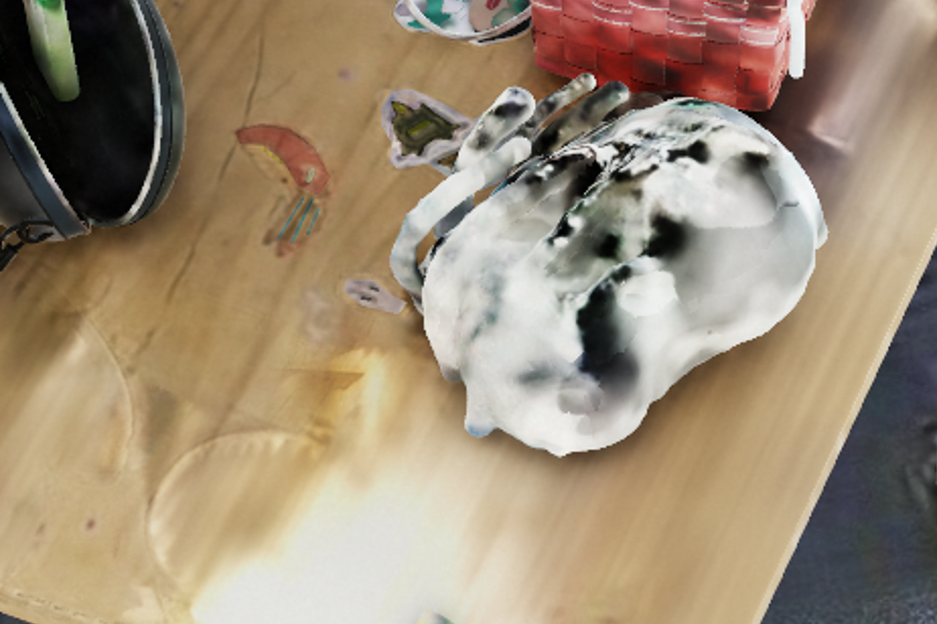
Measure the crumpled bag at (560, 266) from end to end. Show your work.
True size ≈ 16.0 cm
Edges: (438, 358), (755, 121)
Size in the image = sqrt((755 - 438)^2 + (358 - 121)^2) = 396 px
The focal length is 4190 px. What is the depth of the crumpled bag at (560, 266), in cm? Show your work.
Depth = focal length * true size / size in the image = 4190 * 16.0 / 396 = 169.3 cm
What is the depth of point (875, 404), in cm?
236.6
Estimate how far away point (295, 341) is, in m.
1.72
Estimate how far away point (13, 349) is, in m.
1.72
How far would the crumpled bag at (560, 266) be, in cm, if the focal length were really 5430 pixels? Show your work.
Depth = focal length * true size / size in the image = 5430 * 16.0 / 396 = 219.4 cm
